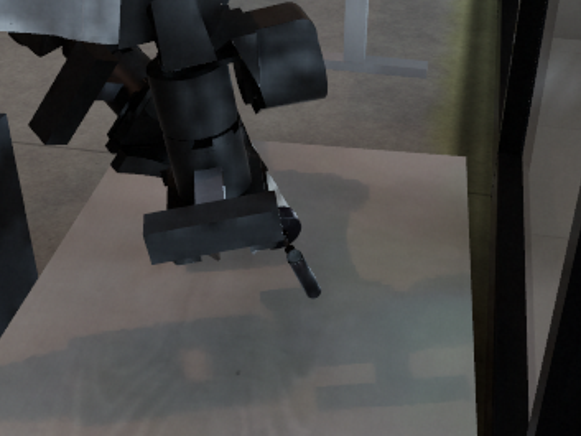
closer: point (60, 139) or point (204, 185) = point (204, 185)
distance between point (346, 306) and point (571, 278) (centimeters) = 21
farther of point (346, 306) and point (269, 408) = point (346, 306)
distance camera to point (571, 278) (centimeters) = 79
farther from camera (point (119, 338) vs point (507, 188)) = point (507, 188)
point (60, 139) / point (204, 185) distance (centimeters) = 18
